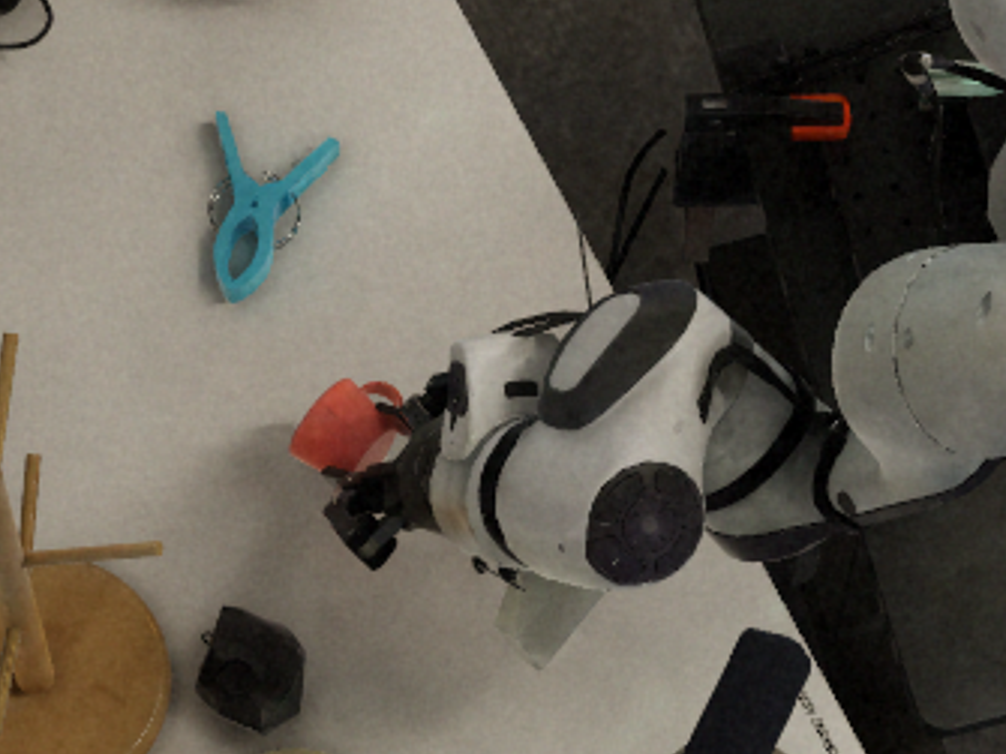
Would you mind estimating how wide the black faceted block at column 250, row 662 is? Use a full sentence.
The span of the black faceted block at column 250, row 662 from edge to edge is 0.06m.
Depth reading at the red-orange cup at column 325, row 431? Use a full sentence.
The depth of the red-orange cup at column 325, row 431 is 2.81m.
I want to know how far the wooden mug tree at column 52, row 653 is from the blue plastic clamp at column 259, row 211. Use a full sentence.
The Euclidean distance from the wooden mug tree at column 52, row 653 to the blue plastic clamp at column 259, row 211 measures 0.31m.
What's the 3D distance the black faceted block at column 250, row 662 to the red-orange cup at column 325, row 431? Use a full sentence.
Measured point to point, the black faceted block at column 250, row 662 and the red-orange cup at column 325, row 431 are 0.15m apart.
